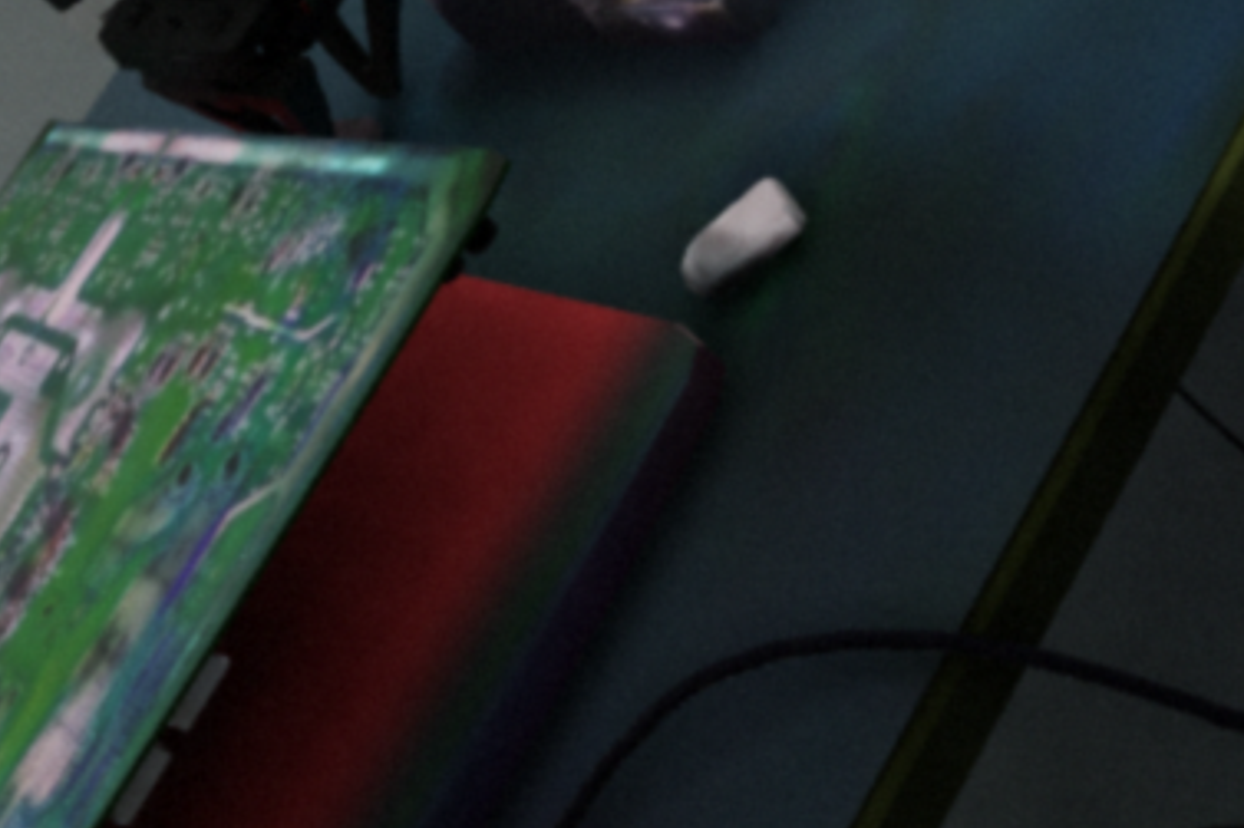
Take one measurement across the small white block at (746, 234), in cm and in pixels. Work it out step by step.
Physical span: about 3.5 cm
Opposite edges: (686, 285), (791, 198)
Apparent span = sqrt((791 - 686)^2 + (285 - 198)^2) = 136 px
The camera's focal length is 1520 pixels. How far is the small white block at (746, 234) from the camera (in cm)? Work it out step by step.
Depth = focal length * physical span / apparent span = 1520 * 3.5 / 136 = 39.1 cm
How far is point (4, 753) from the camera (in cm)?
35.7
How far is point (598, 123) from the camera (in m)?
0.49
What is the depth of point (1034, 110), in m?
0.36
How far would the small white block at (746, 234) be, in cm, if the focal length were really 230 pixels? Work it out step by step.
Depth = focal length * physical span / apparent span = 230 * 3.5 / 136 = 5.9 cm
